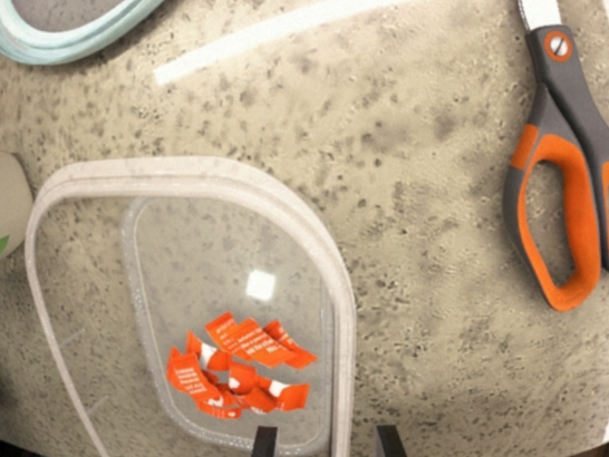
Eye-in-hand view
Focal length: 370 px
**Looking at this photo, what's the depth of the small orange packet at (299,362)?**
16.9cm.

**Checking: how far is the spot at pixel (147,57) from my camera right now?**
14.4cm.

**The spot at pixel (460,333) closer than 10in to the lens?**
Yep.

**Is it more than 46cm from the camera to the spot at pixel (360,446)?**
Nope.

